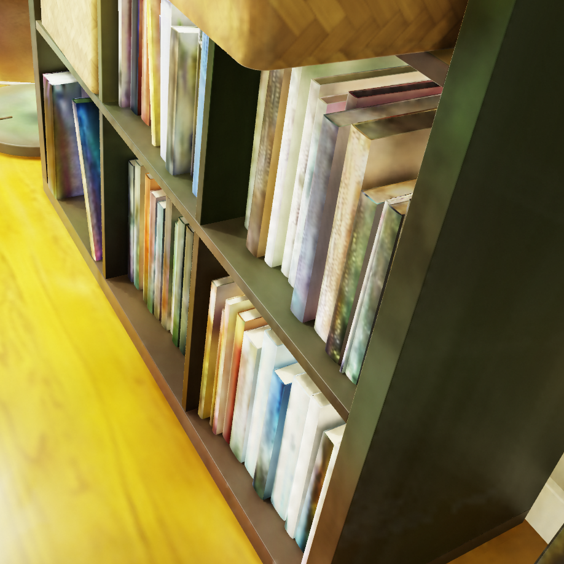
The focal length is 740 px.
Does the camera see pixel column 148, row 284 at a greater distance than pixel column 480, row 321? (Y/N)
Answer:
Y
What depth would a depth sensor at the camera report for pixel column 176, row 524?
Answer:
103.2 centimetres
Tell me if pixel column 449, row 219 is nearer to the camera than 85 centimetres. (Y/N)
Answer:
Y
